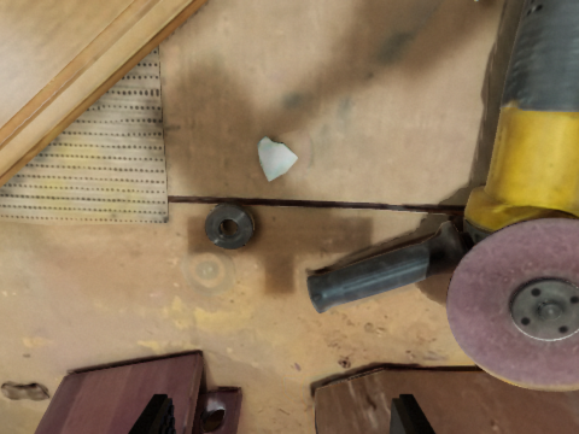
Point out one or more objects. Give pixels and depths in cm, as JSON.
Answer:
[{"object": "grey metal ring", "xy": [244, 224], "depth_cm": 28.5}, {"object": "beige mat", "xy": [117, 162], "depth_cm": 27.5}, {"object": "small white shard", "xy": [281, 157], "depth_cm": 26.9}, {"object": "yellow angle grinder", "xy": [528, 251], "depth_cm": 20.3}]

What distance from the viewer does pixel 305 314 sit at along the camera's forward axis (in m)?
0.33

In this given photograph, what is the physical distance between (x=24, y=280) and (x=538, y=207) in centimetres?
41.7

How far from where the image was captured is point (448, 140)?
0.27m

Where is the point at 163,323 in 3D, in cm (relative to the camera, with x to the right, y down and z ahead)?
(-12.1, 10.2, 33.0)

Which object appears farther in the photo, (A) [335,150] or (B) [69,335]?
(B) [69,335]

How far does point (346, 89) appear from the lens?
25.6cm

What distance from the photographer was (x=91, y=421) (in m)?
0.30

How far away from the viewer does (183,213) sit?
291 mm

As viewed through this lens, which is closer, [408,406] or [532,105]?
[408,406]

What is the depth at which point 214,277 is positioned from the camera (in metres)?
0.31

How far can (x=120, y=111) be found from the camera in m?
0.26

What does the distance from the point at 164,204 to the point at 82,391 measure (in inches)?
7.92

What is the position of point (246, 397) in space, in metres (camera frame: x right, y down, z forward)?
(-0.045, 0.189, 0.362)

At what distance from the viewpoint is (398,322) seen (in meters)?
0.33

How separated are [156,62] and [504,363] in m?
0.31

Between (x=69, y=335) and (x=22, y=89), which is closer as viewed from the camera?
(x=22, y=89)

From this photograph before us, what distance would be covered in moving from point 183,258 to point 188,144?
4.00 inches
